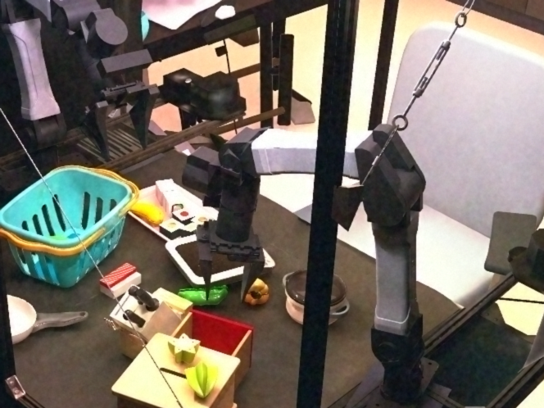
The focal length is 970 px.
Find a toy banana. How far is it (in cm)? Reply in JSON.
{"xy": [138, 210], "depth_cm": 200.7}
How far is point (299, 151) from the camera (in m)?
1.433
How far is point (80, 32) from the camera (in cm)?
170.4
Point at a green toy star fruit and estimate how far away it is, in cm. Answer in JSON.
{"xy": [183, 350], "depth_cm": 149.1}
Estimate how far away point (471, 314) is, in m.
1.823
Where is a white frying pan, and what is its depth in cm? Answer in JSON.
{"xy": [20, 307], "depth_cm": 173.3}
